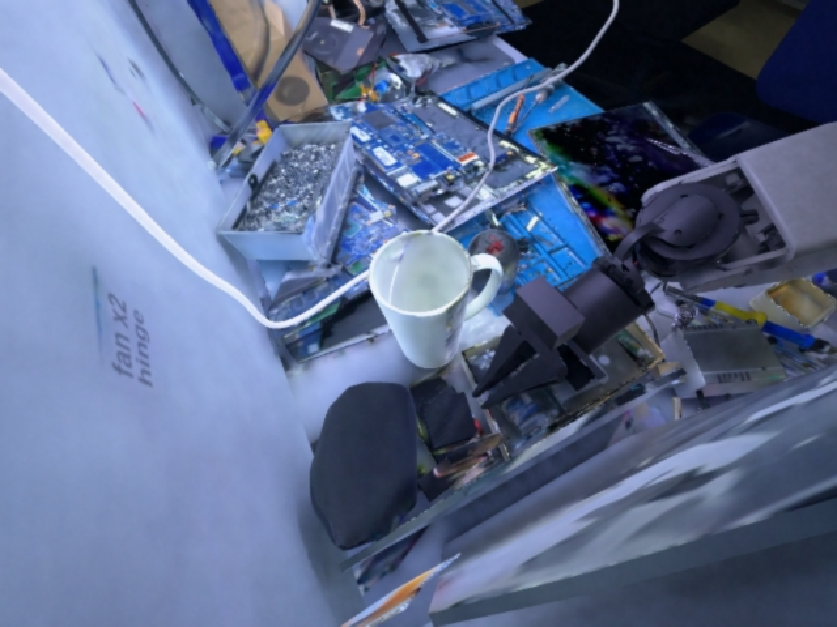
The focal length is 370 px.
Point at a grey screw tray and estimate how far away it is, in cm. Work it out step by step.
Pixel: (339, 169)
Edge pixels: (250, 171), (338, 204)
Size in pixels = sqrt((338 - 250)^2 + (204 - 171)^2) = 94 px
Physical size: about 12.3 cm
Depth = focal length * physical size / size in pixels = 370 * 12.3 / 94 = 48.4 cm
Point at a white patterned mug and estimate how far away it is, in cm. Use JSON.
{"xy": [432, 290], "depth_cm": 40.4}
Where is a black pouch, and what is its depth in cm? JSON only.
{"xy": [347, 451], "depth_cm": 27.4}
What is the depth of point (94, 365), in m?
0.152
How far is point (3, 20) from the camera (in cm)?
21.0
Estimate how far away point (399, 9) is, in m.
0.823
